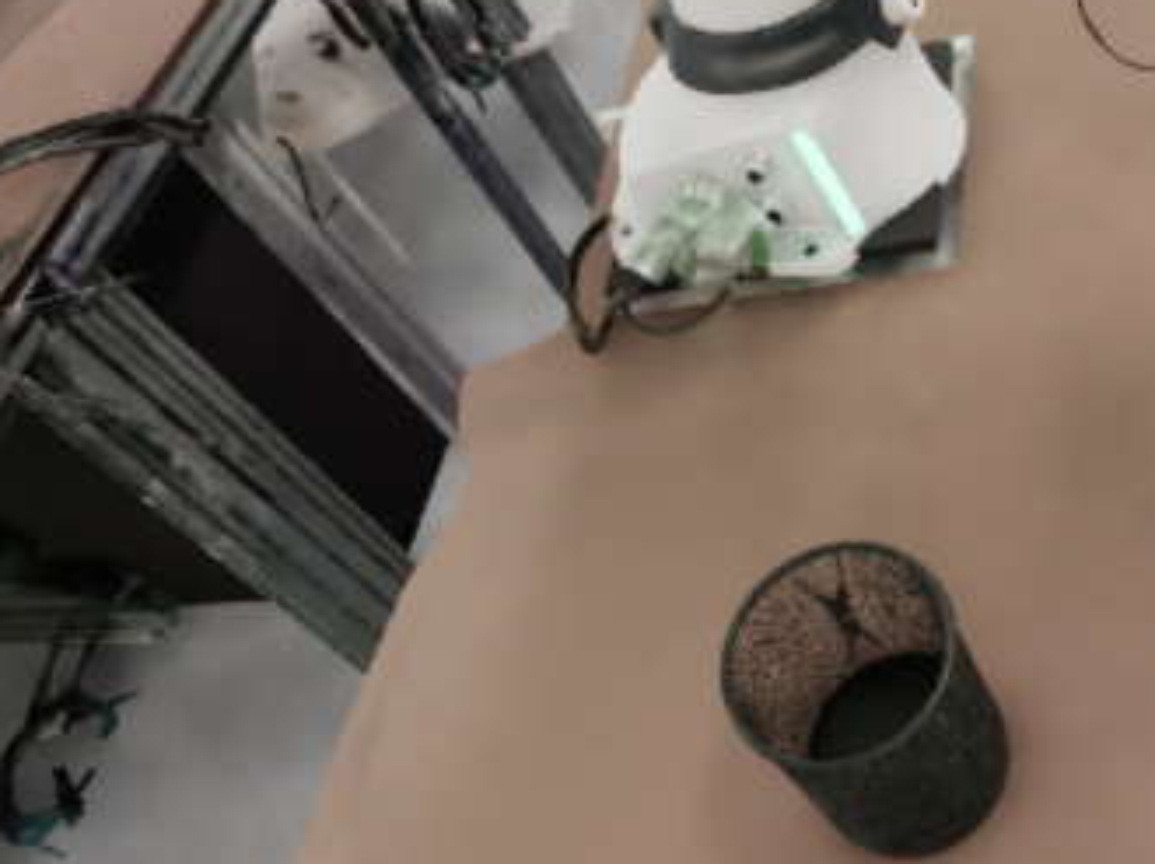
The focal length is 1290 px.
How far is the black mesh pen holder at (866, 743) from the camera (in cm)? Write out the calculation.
Physical span ≈ 12.4 cm
Edges: (761, 580), (991, 810)
Apparent span = √((991 − 761)² + (810 − 580)²) = 325 px
Distance from the camera = focal length × physical span / apparent span = 1290 × 12.4 / 325 = 49.2 cm
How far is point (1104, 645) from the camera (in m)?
0.529
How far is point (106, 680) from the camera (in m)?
1.857
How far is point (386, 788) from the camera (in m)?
0.618
